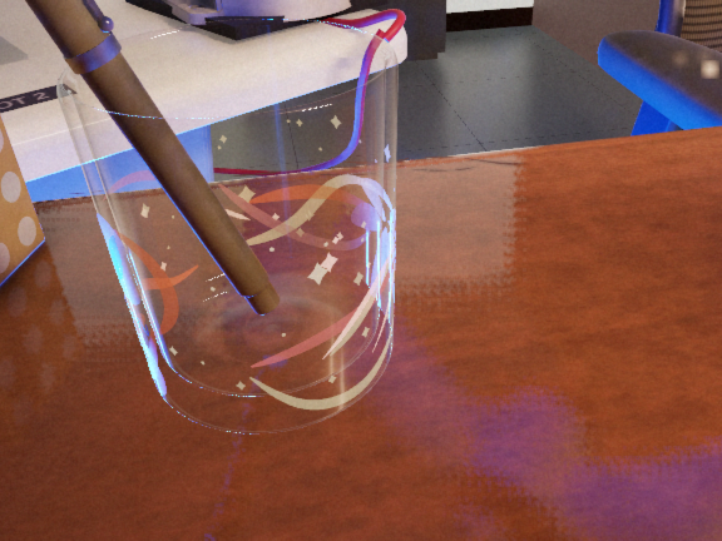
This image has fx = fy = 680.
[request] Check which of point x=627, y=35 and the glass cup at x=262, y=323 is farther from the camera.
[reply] point x=627, y=35
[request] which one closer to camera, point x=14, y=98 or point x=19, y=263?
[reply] point x=19, y=263
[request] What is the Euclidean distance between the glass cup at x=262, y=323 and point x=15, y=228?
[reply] 14.5 cm
